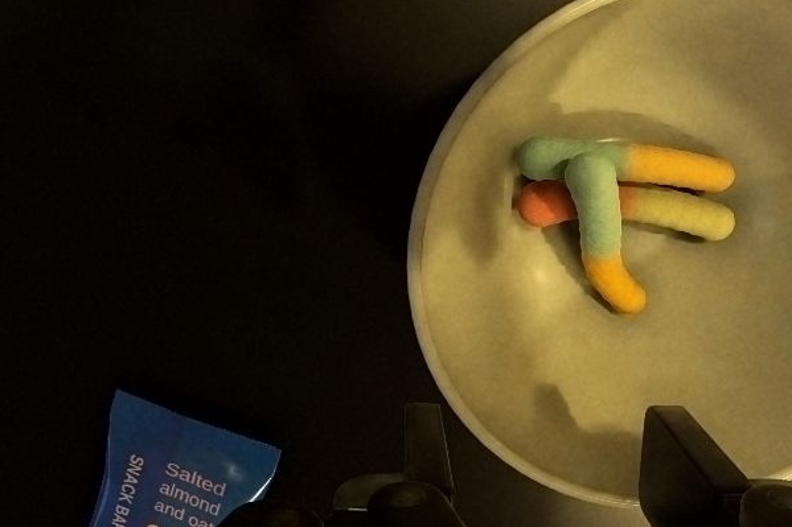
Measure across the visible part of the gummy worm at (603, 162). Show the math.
True span ≈ 5.6 cm
Endpoints: (515, 156), (733, 171)
Span in pixels = √((733 − 515)² + (171 − 156)²) = 219 px
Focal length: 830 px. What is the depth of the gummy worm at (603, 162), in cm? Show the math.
Distance from the camera = focal length × true span ÷ span in pixels = 830 × 5.6 ÷ 219 = 21.2 cm
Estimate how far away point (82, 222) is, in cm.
23.4
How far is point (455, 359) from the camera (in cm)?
18.8
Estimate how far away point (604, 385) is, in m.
0.221
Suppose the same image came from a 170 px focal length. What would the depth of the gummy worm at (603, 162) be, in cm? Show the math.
Distance from the camera = focal length × true span ÷ span in pixels = 170 × 5.6 ÷ 219 = 4.3 cm
